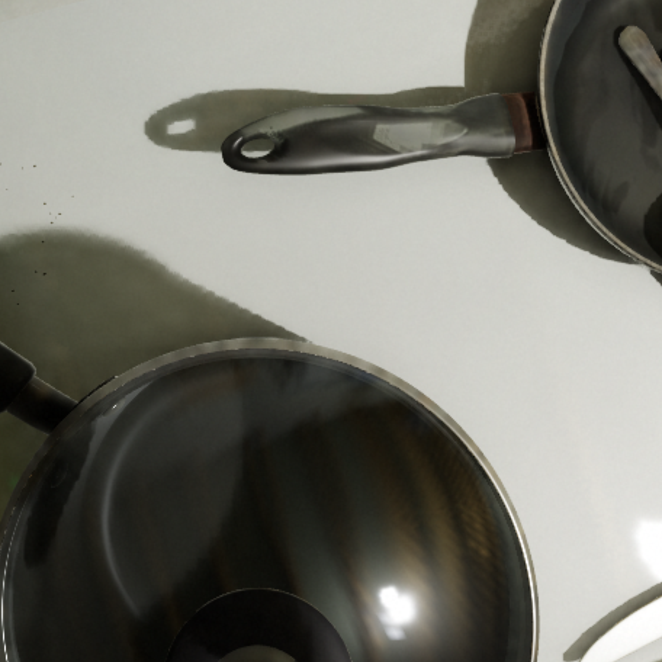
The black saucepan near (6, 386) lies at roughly 9.9 inches from the camera.
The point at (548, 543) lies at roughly 15.9 inches from the camera.
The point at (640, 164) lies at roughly 15.9 inches from the camera.
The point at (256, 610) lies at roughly 8.0 inches from the camera.
